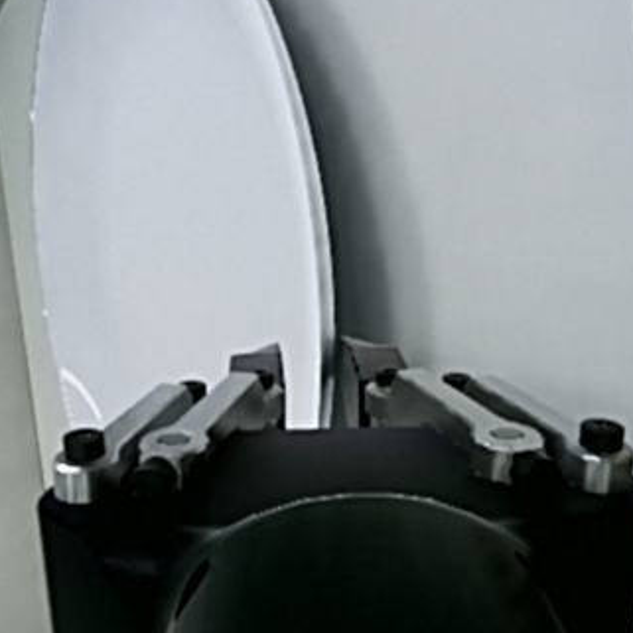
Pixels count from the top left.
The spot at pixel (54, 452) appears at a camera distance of 63 cm.
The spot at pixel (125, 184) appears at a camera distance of 40 cm.
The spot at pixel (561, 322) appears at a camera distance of 19 cm.
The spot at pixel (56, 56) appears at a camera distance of 41 cm.
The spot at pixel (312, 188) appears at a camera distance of 21 cm.
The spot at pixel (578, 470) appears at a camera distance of 12 cm.
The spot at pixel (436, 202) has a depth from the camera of 22 cm.
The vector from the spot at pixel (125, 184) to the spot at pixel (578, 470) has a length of 32 cm.
